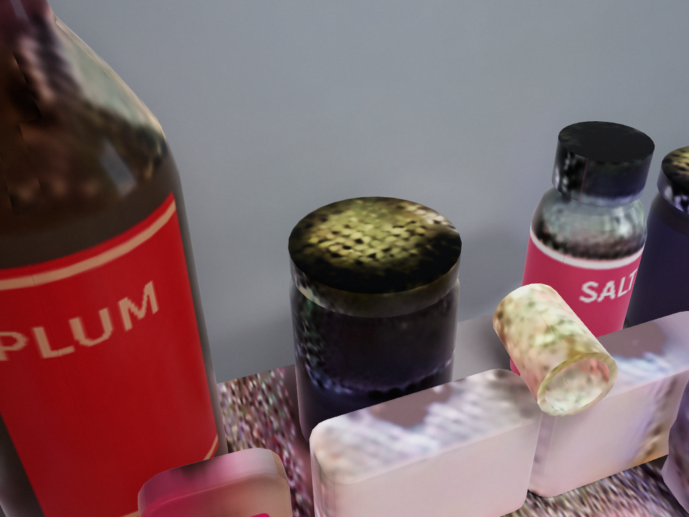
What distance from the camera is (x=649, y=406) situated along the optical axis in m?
0.280

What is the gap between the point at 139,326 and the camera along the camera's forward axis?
0.703 ft

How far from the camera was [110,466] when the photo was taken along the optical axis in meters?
0.233

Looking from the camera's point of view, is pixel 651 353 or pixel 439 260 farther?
pixel 651 353

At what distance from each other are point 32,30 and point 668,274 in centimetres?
28.3

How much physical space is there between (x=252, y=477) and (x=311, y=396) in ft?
0.237

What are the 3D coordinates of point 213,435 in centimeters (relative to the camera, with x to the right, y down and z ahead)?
(-4.9, 6.7, 27.3)

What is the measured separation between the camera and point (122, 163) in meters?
0.196

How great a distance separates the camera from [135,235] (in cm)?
20.1

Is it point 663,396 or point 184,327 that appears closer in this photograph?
point 184,327

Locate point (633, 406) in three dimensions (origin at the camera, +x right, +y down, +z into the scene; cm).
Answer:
(11.0, 5.7, 27.5)

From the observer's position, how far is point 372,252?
26.1 cm

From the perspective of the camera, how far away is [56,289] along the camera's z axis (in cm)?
19.2

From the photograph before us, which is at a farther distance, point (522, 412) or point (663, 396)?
point (663, 396)

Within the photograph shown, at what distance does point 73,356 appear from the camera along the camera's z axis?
0.205 m

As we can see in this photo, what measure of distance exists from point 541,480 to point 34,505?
0.187 m

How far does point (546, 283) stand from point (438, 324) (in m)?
0.064

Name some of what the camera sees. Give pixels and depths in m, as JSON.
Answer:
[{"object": "small mottled cylinder", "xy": [569, 384], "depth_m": 0.263}]
